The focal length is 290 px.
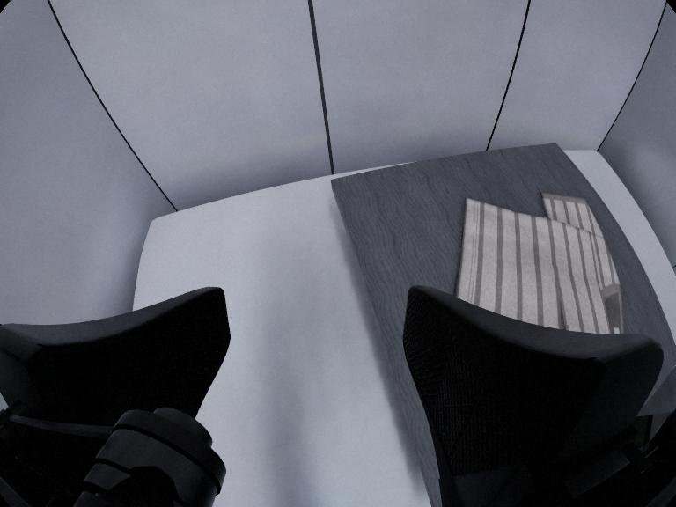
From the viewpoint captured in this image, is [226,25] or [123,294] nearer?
[226,25]

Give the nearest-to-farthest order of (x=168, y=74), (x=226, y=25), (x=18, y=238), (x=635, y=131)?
(x=18, y=238), (x=226, y=25), (x=168, y=74), (x=635, y=131)

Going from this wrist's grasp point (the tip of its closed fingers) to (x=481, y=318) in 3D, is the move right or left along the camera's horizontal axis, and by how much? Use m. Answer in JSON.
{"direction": "right", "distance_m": 0.037}

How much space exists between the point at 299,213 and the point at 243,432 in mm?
363

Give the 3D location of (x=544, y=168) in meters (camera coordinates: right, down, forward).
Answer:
(0.351, -0.144, 0.383)

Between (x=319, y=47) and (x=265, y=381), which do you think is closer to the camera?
(x=265, y=381)

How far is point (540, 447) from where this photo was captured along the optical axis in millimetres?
23

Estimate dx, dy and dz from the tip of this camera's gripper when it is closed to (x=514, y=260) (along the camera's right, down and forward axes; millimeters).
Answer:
(222, -12, 211)

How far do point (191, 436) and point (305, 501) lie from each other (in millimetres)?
402

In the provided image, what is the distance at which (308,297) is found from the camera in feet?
1.362

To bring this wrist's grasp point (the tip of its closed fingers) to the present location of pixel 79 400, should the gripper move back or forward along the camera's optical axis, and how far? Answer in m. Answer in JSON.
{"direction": "back", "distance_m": 0.065}

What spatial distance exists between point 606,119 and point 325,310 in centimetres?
86.7

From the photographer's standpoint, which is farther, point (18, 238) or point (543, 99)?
point (543, 99)

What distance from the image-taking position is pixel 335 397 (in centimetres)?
34.1

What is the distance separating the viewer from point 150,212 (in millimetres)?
519

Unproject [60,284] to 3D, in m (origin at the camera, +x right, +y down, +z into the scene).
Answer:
(-0.397, 0.045, 0.269)

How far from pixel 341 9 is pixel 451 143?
41.5 cm

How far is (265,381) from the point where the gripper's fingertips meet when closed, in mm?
321

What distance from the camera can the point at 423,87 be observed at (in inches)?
18.76

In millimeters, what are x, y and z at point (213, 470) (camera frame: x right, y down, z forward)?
(-8, 13, 13)

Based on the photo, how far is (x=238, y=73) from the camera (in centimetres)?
39.1

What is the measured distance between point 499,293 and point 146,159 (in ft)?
2.164

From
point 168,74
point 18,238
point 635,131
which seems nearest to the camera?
point 18,238

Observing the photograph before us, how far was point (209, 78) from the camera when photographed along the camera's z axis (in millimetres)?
384

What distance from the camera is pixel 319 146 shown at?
0.566m

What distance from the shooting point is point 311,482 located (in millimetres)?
283

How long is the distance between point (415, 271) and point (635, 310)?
1.163 ft
